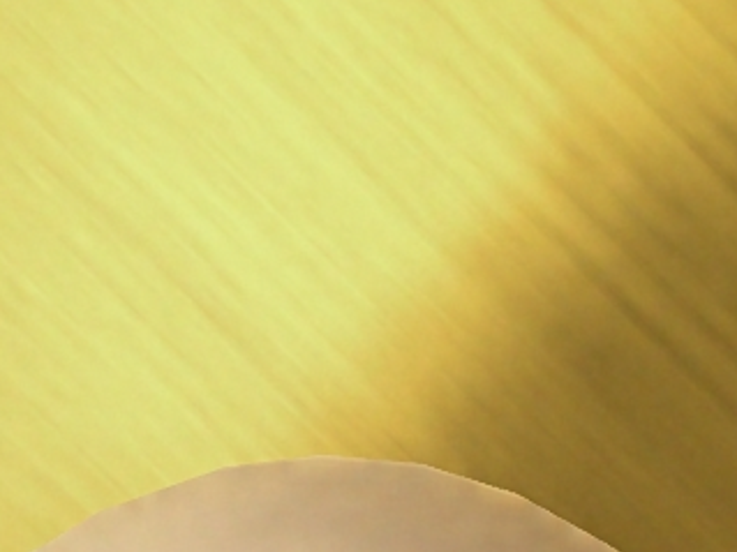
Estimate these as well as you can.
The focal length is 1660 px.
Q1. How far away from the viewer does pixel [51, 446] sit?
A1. 0.19 meters

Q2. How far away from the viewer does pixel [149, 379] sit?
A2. 0.19 meters

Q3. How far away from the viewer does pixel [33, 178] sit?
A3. 0.19 meters

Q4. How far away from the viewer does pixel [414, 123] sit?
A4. 0.18 meters

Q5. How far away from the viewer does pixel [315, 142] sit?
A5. 0.18 meters

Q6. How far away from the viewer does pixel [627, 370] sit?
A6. 0.18 meters

